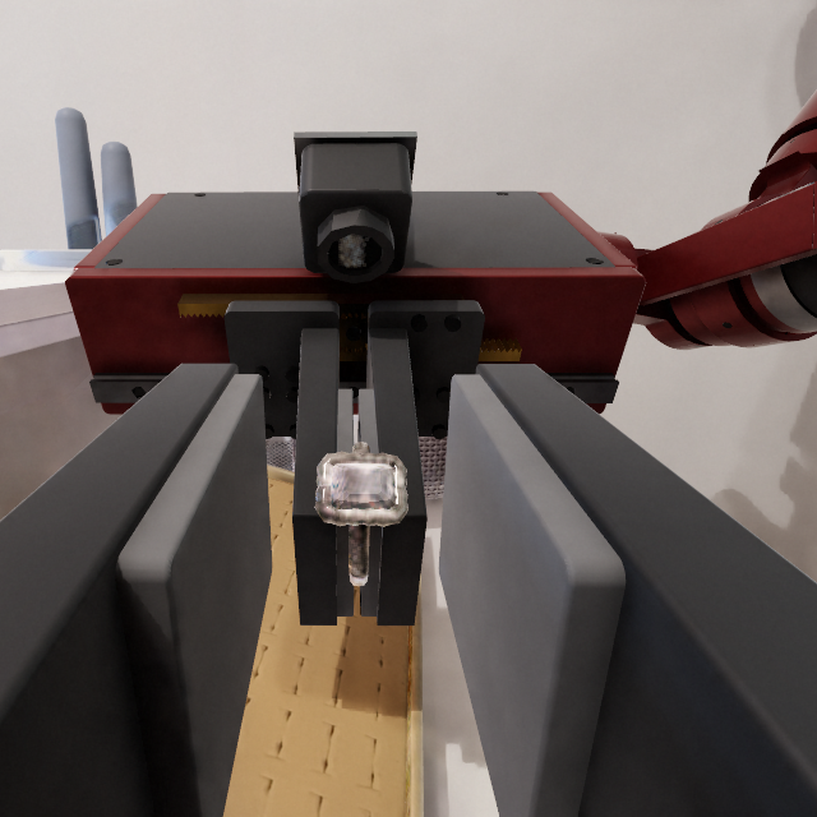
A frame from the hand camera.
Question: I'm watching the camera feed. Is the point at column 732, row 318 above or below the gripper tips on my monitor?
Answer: In the picture, the point at column 732, row 318 is above the gripper tips.

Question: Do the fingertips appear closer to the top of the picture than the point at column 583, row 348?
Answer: No.

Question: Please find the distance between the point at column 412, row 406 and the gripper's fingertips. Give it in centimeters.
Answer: Distance is 4.3 centimetres.

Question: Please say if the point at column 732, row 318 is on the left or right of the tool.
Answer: For the point at column 732, row 318, it's right.

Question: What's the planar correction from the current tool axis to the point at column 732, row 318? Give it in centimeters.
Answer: Go 23.0 centimetres to the right and 3.5 centimetres down.

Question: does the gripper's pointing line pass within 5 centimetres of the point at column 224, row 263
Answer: Yes

